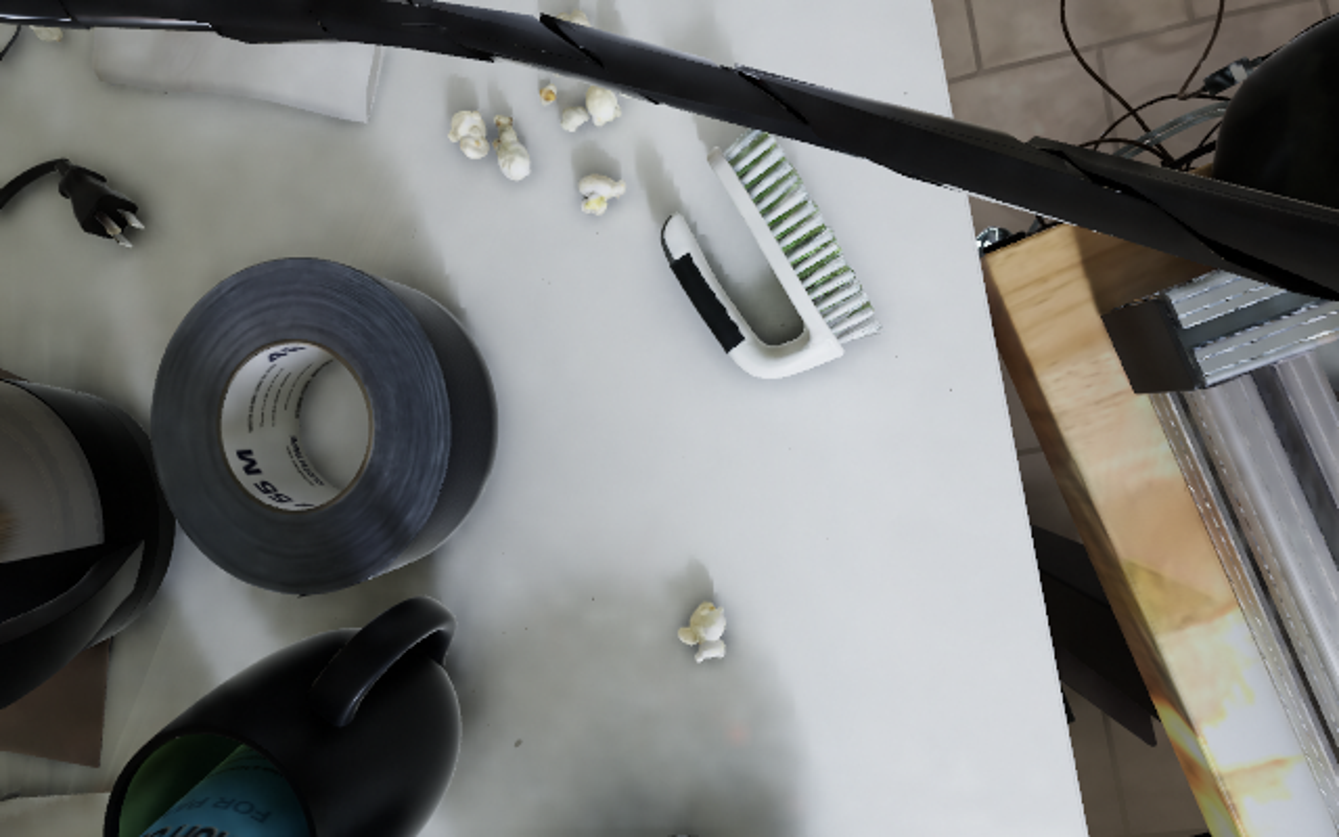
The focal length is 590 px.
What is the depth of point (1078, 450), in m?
0.259
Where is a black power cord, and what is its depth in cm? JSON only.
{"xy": [103, 204], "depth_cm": 31.7}
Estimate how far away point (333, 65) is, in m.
0.307
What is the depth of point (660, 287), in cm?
29.0
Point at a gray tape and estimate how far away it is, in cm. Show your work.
Position in the image: (268, 492)
Edge pixels: (156, 377), (484, 487)
Apparent span = sqrt((484 - 156)**2 + (487 - 377)**2) = 346 px
Actual span ~ 16.1 cm
Distance = focal length * actual span / apparent span = 590 * 16.1 / 346 = 27.5 cm
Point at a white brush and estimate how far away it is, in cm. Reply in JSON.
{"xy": [762, 178], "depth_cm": 25.5}
